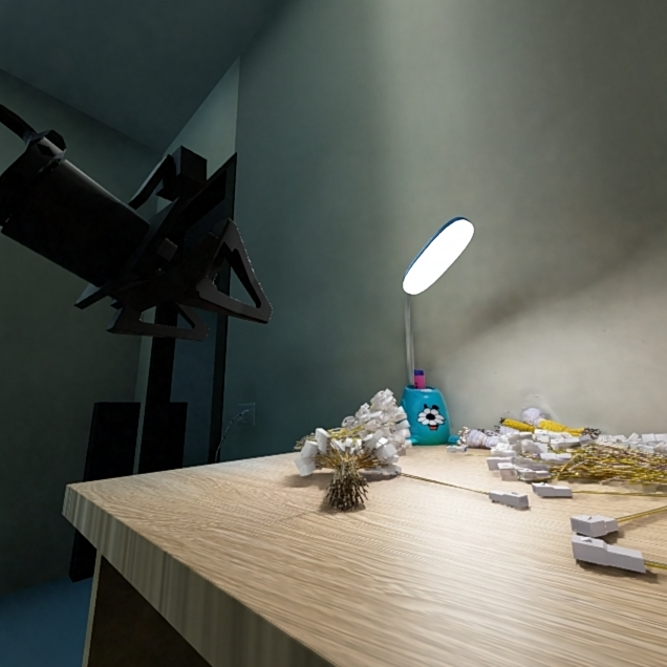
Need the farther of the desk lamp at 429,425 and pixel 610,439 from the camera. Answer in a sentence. Comparing pixel 610,439 and the desk lamp at 429,425, the more distant object is the desk lamp at 429,425.
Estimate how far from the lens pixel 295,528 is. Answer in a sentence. The distance between the lens and pixel 295,528 is 21.6 cm.
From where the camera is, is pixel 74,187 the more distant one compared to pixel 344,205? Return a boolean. False
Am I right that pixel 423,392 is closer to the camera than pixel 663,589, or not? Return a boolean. False
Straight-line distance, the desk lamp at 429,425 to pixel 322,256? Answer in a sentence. The real-world distance between the desk lamp at 429,425 and pixel 322,256 is approximately 69.5 cm.
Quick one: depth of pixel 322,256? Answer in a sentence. Along the camera's viewing axis, pixel 322,256 is 112.9 cm out.
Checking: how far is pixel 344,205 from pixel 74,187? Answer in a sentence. The real-world distance between pixel 344,205 and pixel 74,187 is approximately 98.9 cm.
